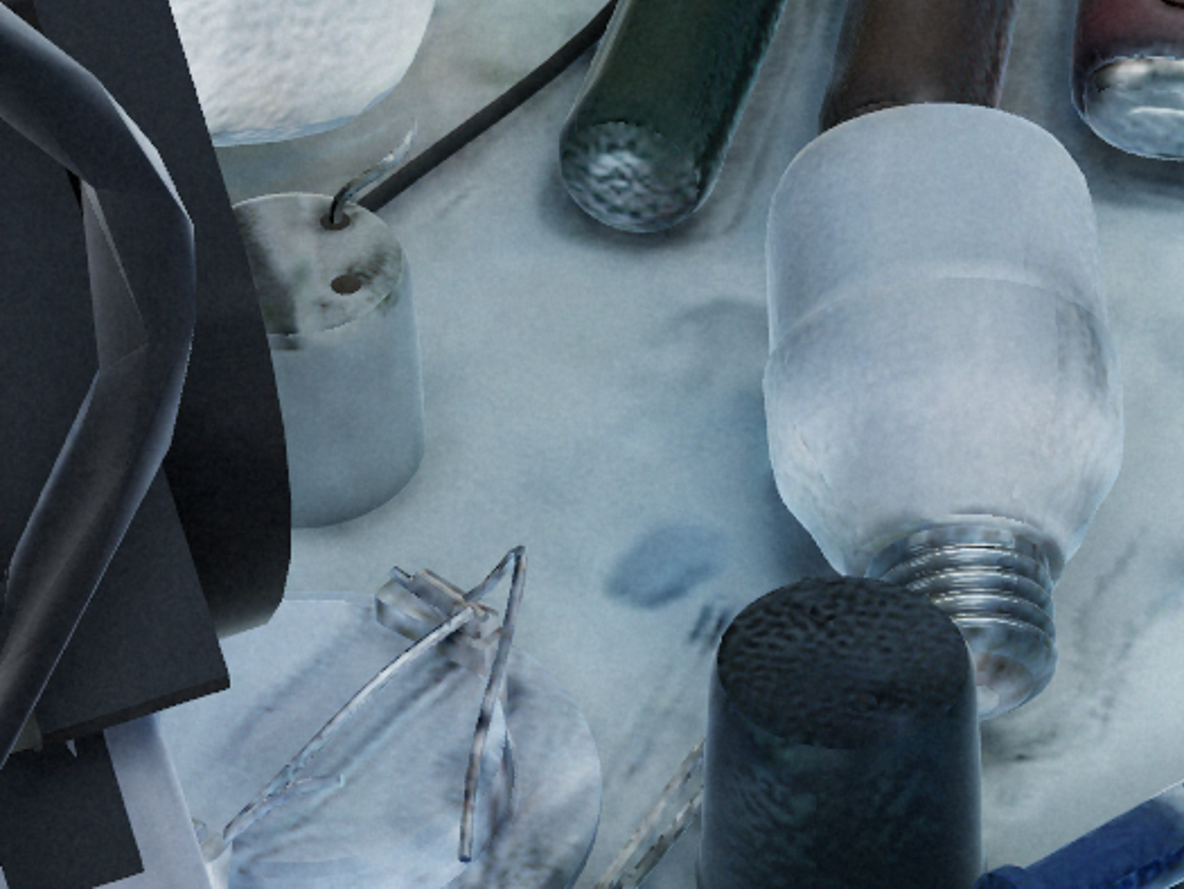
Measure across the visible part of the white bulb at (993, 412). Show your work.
Real size: about 4.9 cm
Endpoints: (766, 412), (1122, 412)
Size in the image = 1122 - 766 = 356 px
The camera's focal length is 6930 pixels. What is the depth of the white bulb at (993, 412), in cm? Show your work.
Distance from the camera = focal length * real size / size in the image = 6930 * 4.9 / 356 = 95.4 cm
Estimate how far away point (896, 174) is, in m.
0.959
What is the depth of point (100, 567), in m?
0.479
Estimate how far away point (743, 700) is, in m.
0.898
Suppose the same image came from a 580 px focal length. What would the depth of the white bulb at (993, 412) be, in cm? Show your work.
Distance from the camera = focal length * real size / size in the image = 580 * 4.9 / 356 = 8.0 cm
